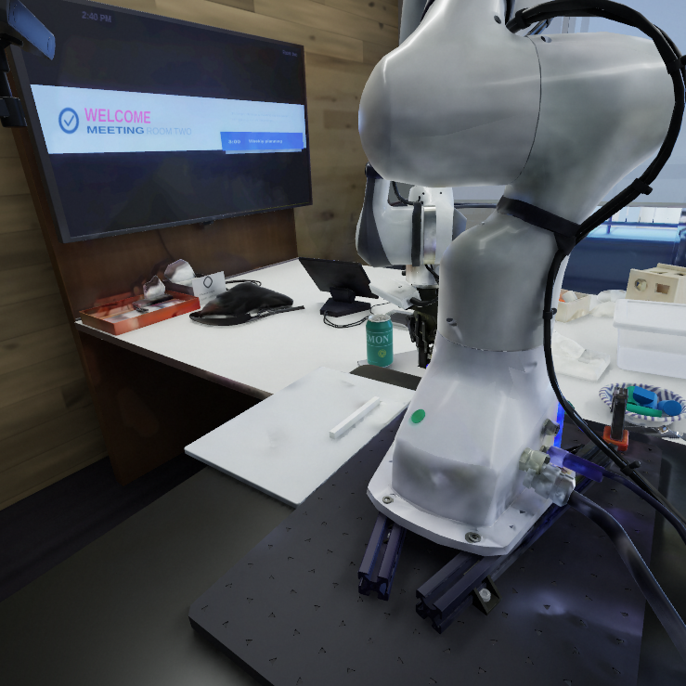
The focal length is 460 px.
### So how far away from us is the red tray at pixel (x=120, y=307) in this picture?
1717 mm

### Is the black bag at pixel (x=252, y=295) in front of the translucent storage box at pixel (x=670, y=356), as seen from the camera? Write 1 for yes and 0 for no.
0

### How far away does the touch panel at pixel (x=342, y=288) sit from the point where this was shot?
1568 mm

